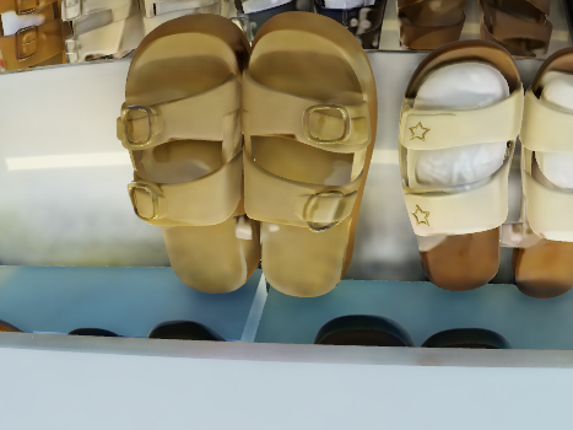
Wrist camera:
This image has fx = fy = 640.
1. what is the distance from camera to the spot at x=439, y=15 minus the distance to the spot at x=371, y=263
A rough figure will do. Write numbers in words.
Six inches.
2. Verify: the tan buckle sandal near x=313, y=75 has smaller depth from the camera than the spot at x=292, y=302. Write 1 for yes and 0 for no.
1
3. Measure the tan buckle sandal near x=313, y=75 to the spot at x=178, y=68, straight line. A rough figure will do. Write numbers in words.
Four inches.
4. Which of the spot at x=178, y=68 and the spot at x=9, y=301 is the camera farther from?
The spot at x=9, y=301.
